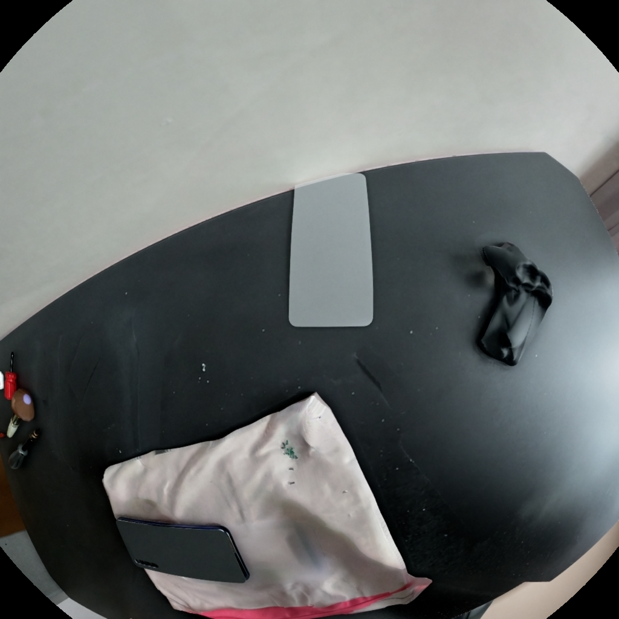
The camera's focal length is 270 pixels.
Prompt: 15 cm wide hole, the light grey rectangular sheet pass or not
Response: Yes

